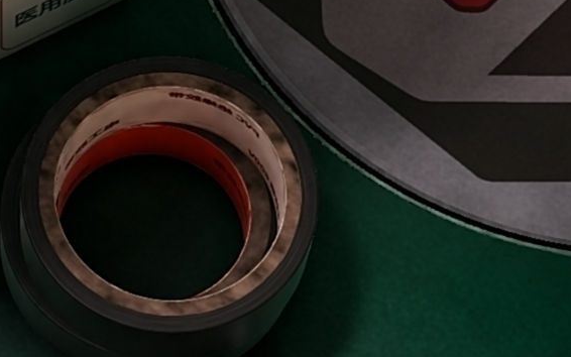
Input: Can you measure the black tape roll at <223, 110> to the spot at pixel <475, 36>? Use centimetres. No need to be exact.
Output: ~7 centimetres
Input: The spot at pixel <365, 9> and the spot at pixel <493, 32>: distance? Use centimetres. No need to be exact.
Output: ~3 centimetres
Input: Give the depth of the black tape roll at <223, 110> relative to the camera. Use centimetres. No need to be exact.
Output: ~58 centimetres
